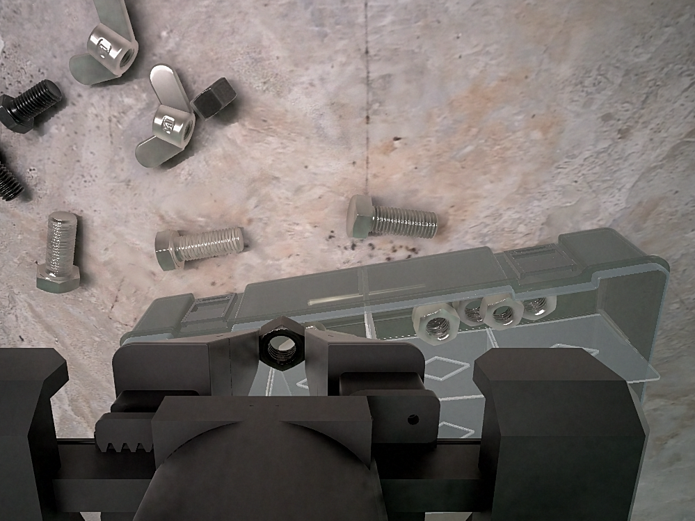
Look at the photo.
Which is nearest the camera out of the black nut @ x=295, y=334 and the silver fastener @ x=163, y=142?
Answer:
the black nut
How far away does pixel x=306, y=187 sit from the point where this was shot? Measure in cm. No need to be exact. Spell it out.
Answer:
twenty-six centimetres
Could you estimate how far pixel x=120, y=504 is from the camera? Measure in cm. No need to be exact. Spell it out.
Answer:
eleven centimetres
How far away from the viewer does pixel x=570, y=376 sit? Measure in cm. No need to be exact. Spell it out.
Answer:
twelve centimetres
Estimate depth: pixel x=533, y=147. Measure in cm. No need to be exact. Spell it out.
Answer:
twenty-five centimetres
